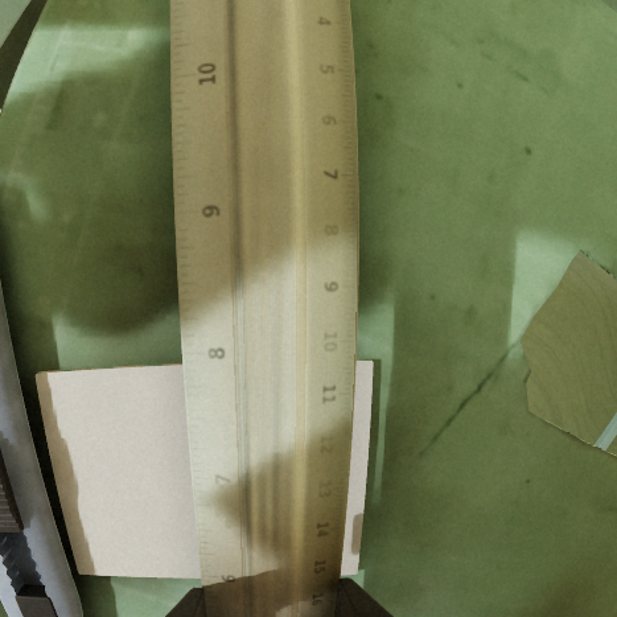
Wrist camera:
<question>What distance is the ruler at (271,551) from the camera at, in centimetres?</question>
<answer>roughly 9.0 centimeters</answer>
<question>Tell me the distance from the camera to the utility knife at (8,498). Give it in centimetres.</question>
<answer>roughly 10.3 centimeters</answer>
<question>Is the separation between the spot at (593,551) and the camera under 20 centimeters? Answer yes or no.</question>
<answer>yes</answer>
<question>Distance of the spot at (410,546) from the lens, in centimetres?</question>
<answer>roughly 13.0 centimeters</answer>
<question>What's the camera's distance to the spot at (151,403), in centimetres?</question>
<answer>roughly 11.5 centimeters</answer>
